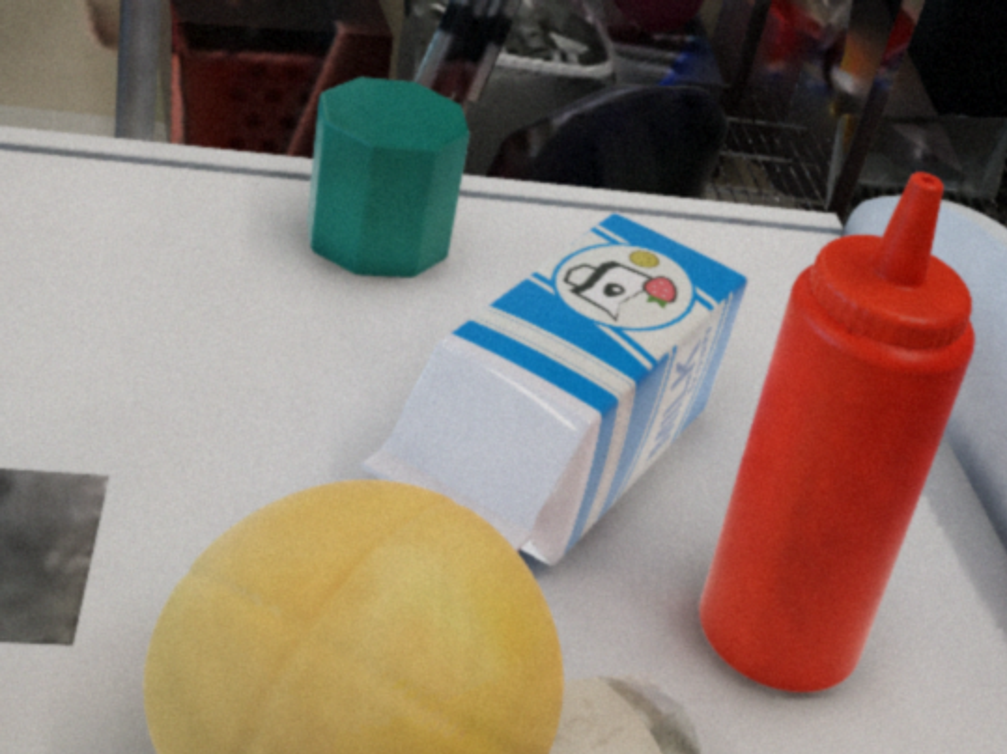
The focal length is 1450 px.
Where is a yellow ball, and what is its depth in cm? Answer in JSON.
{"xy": [346, 641], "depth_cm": 20.8}
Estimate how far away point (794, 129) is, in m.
2.218
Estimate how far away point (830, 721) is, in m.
0.299
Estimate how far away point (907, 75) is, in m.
2.235
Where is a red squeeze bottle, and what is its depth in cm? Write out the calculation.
Location: (845, 340)
Edges: (758, 403), (934, 456)
Size in the image = √((934 - 758)² + (456 - 403)²) = 184 px
Actual size ≈ 3.4 cm
Depth = focal length · actual size / size in the image = 1450 · 3.4 / 184 = 26.8 cm
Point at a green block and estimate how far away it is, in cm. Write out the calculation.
Location: (385, 129)
Edges: (377, 276), (397, 80)
Size in the image = √((397 - 377)² + (276 - 80)²) = 197 px
Actual size ≈ 5.3 cm
Depth = focal length · actual size / size in the image = 1450 · 5.3 / 197 = 39.0 cm
